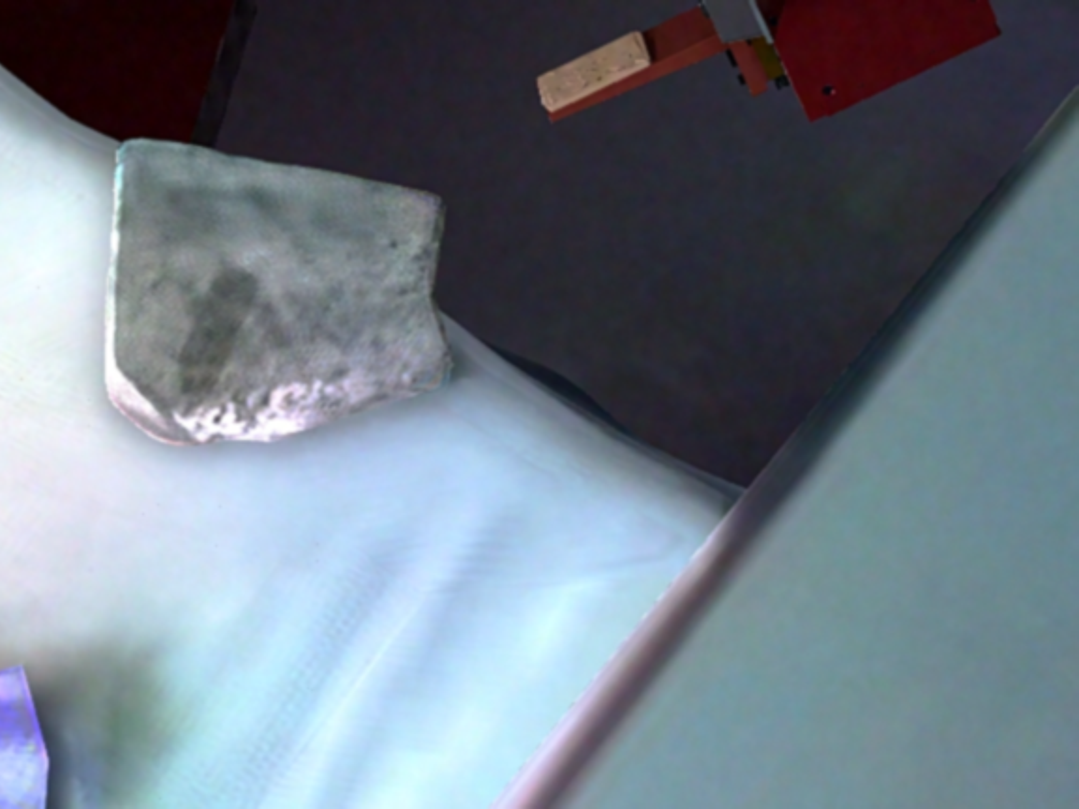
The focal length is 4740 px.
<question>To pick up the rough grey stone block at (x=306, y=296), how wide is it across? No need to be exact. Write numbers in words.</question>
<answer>twelve centimetres</answer>
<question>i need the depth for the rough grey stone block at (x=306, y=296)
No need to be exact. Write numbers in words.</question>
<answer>one hundred sixty-nine centimetres</answer>
